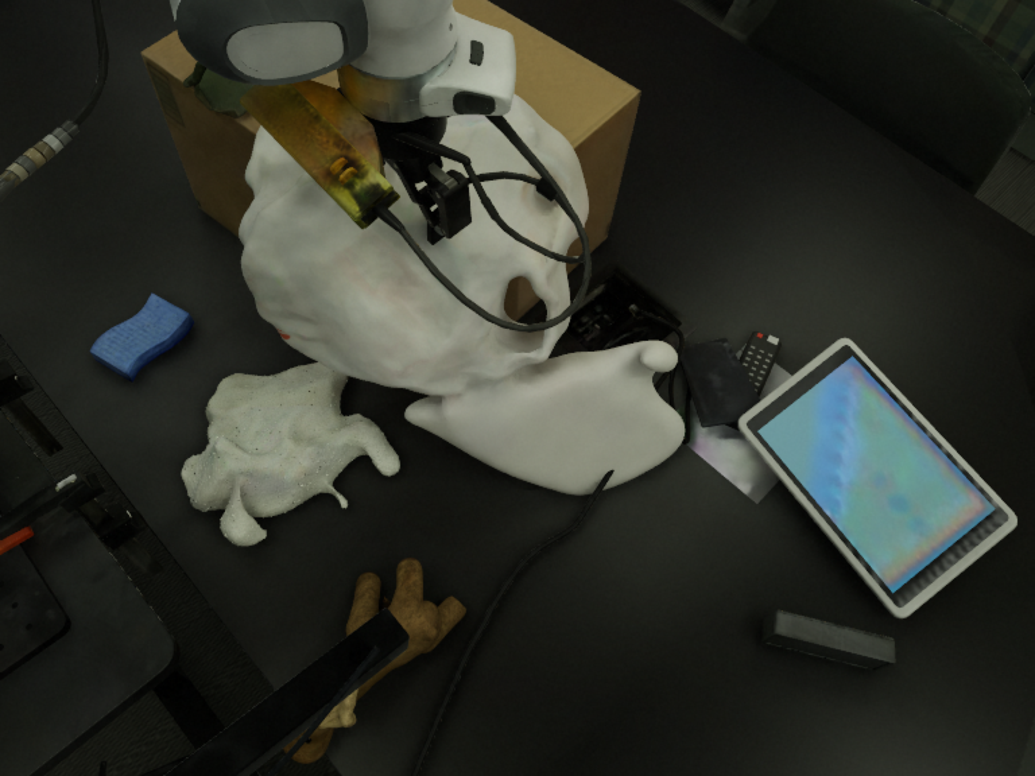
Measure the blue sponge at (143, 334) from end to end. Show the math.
Physical size ≈ 11.3 cm
Opposite edges: (106, 367), (176, 307)
Size in pixels = √((176 − 106)² + (367 − 307)²) = 92 px
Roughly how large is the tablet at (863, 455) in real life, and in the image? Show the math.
Physical size ≈ 28.8 cm
Opposite edges: (795, 373), (960, 573)
Size in pixels = √((960 − 795)² + (573 − 373)²) = 259 px
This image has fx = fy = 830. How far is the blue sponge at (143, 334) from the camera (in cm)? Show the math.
Distance = focal length × physical size ÷ size in pixels = 830 × 11.3 ÷ 92 = 101.9 cm
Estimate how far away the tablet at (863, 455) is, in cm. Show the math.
Distance = focal length × physical size ÷ size in pixels = 830 × 28.8 ÷ 259 = 92.3 cm
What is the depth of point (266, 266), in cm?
75.5
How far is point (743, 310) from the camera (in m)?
1.16
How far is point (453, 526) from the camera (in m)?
0.97
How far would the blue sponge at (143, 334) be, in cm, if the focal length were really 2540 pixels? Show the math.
Distance = focal length × physical size ÷ size in pixels = 2540 × 11.3 ÷ 92 = 312.0 cm
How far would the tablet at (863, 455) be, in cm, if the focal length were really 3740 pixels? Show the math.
Distance = focal length × physical size ÷ size in pixels = 3740 × 28.8 ÷ 259 = 415.9 cm
